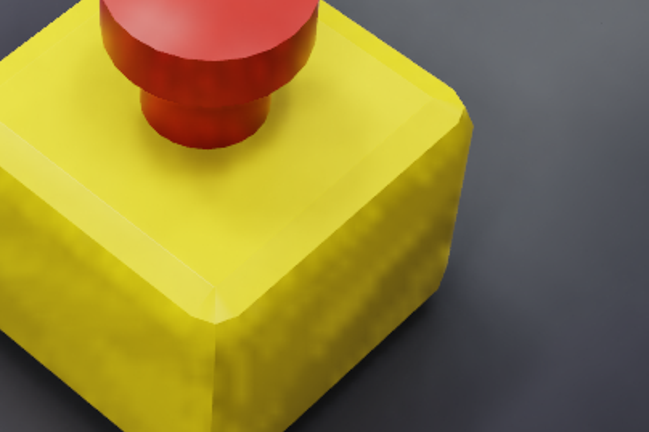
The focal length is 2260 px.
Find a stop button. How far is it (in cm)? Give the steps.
Position in the image: (171, 195)
Edges: (32, 356), (361, 27)
Apparent size = √((361 − 32)² + (356 − 27)²) = 465 px
Physical size ≈ 8.8 cm
Distance = focal length × physical size ÷ apparent size = 2260 × 8.8 ÷ 465 = 42.8 cm
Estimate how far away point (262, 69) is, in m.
0.379
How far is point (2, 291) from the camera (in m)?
0.431
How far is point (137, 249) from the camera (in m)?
0.391
